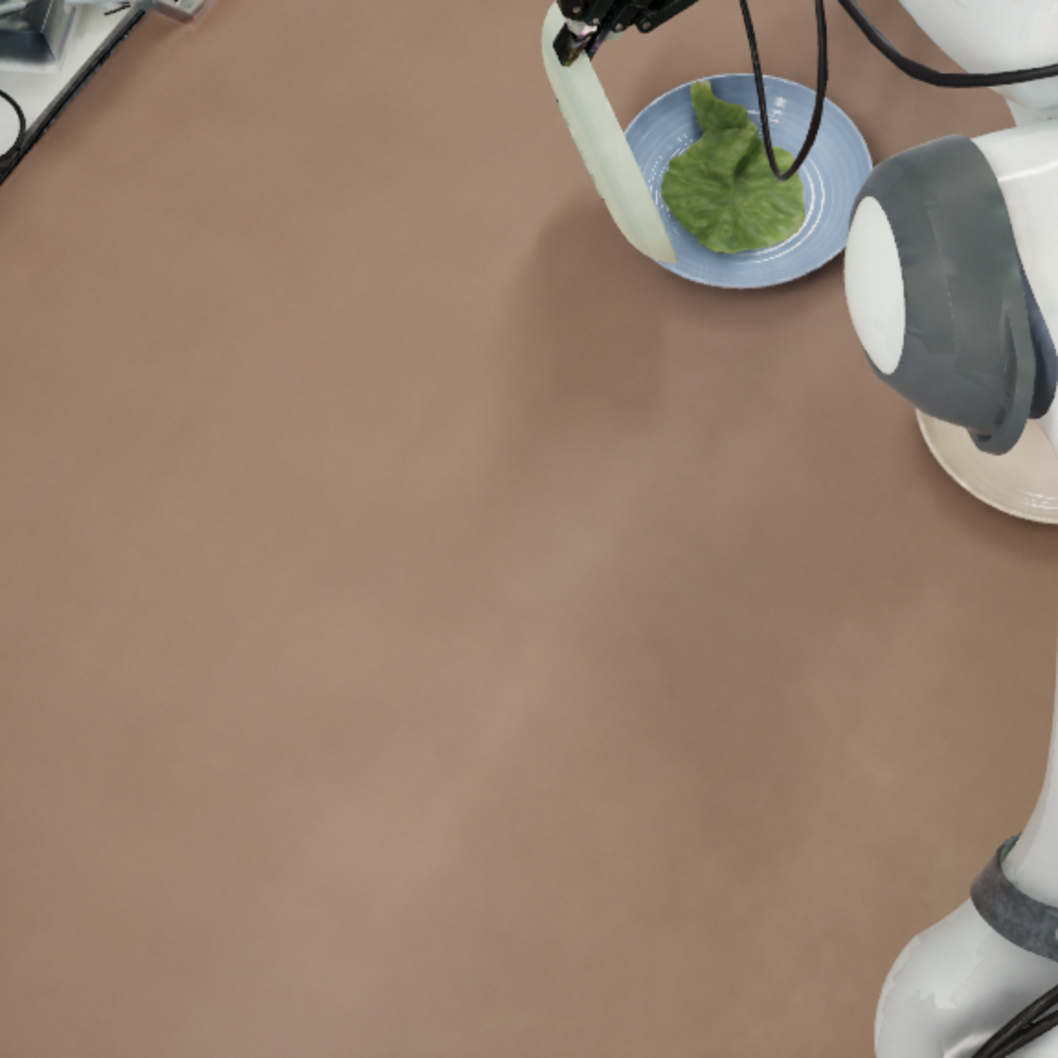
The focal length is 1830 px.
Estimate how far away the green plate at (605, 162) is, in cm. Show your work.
Actual size ~ 17.7 cm
Opposite edges: (545, 20), (655, 260)
Size in pixels = sqrt((655 - 545)**2 + (260 - 20)**2) = 264 px
Depth = focal length * actual size / size in pixels = 1830 * 17.7 / 264 = 122.7 cm
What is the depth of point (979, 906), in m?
0.74
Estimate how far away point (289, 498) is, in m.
1.31
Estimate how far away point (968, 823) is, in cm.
117.9
